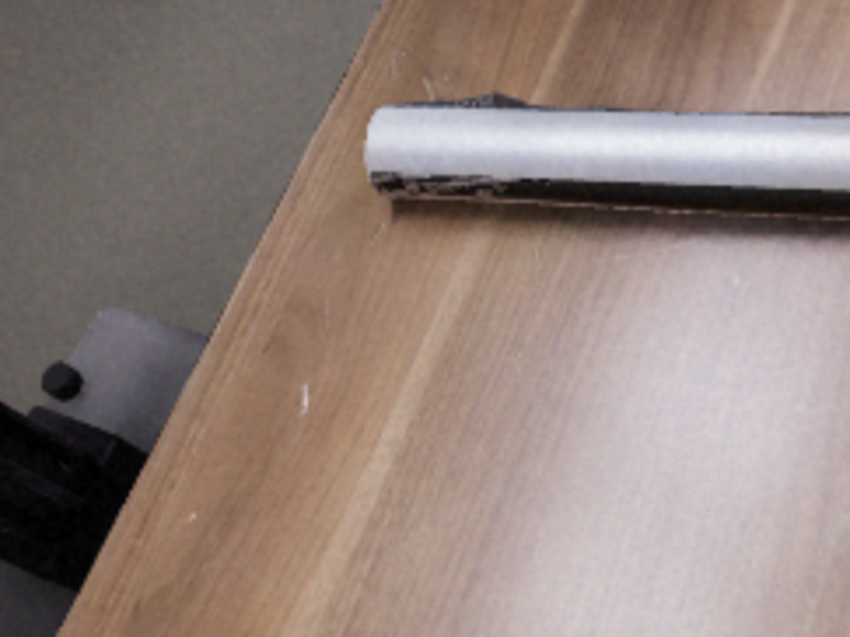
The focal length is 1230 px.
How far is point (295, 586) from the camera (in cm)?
55.0
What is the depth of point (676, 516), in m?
0.520
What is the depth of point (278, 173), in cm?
175.6
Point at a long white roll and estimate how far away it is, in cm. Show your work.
Location: (743, 162)
Edges: (719, 213), (724, 112)
Size in pixels = sqrt((724 - 719)^2 + (213 - 112)^2) = 101 px
True size ≈ 4.5 cm
Depth = focal length * true size / size in pixels = 1230 * 4.5 / 101 = 54.8 cm
